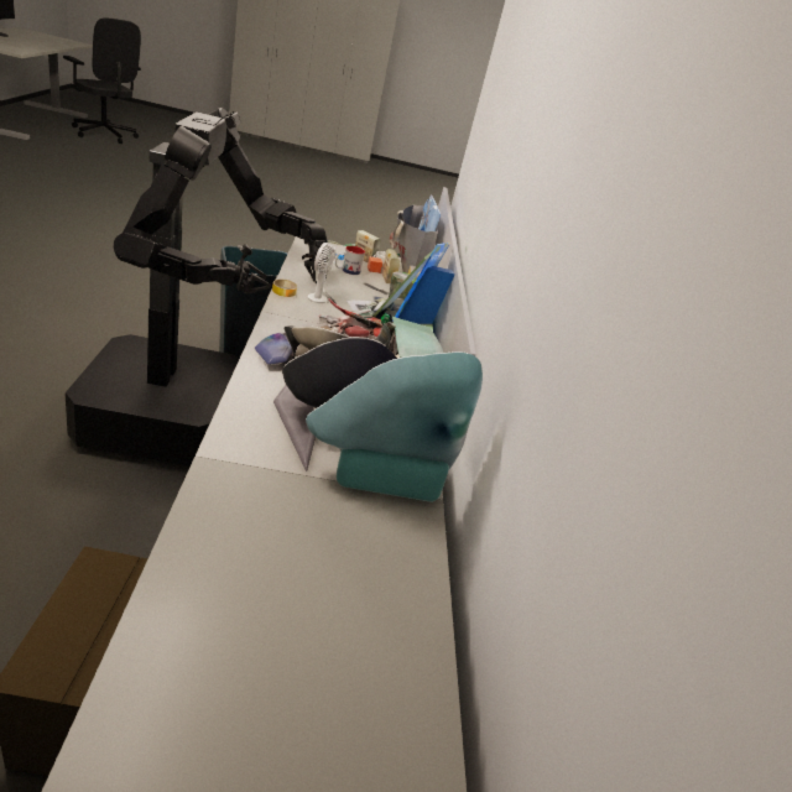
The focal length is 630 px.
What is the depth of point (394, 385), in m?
1.344
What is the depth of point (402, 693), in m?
1.078
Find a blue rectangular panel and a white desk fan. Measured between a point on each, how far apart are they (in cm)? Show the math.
Blue rectangular panel: at (430, 286), depth ≈ 219.7 cm
White desk fan: at (329, 254), depth ≈ 221.0 cm
Gap in the image plane ≈ 36.8 cm
Depth gap = 221.0 − 219.7 = 1.3 cm
Distance = √(gap in the image plane² + depth gap²) = √(36.8² + 1.3²) = 36.8 cm
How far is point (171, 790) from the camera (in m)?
0.878
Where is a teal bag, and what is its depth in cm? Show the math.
Pixel: (416, 439)
Edges: (321, 405), (467, 430)
Size in the image = √((467 − 321)² + (430 − 405)²) = 148 px
Actual size ≈ 33.3 cm
Depth = focal length × actual size ÷ size in the image = 630 × 33.3 ÷ 148 = 141.8 cm
